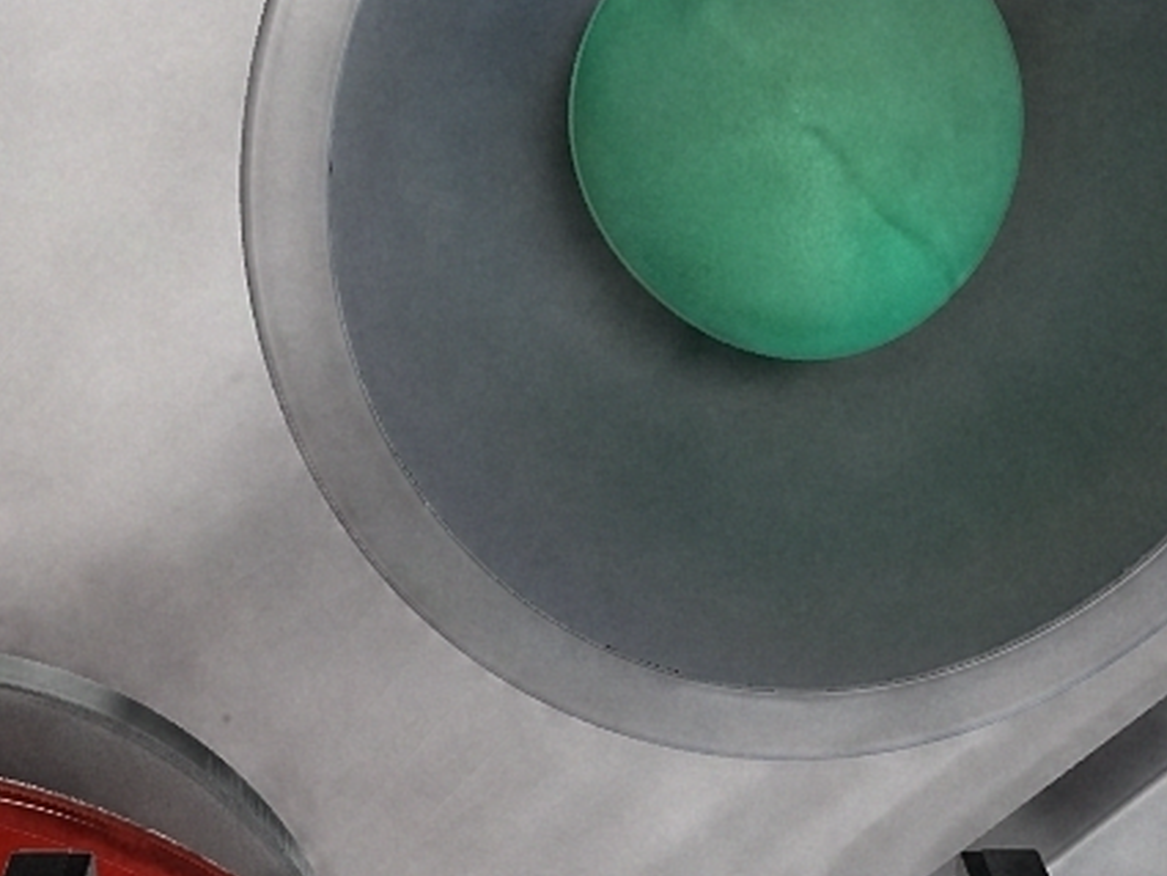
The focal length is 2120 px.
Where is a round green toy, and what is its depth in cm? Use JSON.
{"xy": [712, 141], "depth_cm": 28.9}
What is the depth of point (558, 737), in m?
0.307
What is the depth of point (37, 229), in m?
0.273
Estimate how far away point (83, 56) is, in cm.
26.7
